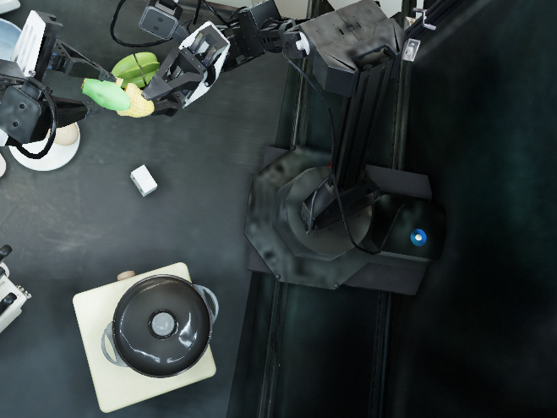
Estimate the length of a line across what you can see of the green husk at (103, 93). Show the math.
True span: about 5.8 cm
Endpoints: (83, 86), (130, 102)
Apparent span = sqrt((130 - 83)^2 + (102 - 86)^2) = 50 px
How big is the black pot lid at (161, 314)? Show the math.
True span: about 12.0 cm
Endpoints: (161, 274), (161, 378)
Apparent span = 378 - 274 = 104 px
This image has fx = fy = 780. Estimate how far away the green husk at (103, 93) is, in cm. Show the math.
Depth = focal length * true span / apparent span = 780 * 5.8 / 50 = 90.5 cm
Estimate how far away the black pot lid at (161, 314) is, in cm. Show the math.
Depth = focal length * true span / apparent span = 780 * 12.0 / 104 = 90.0 cm
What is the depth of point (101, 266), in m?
1.11
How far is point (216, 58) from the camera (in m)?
1.03
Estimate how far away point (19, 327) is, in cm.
106.7
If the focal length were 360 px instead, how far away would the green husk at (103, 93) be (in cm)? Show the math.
Depth = focal length * true span / apparent span = 360 * 5.8 / 50 = 41.8 cm
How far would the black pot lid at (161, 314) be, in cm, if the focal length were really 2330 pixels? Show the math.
Depth = focal length * true span / apparent span = 2330 * 12.0 / 104 = 268.8 cm
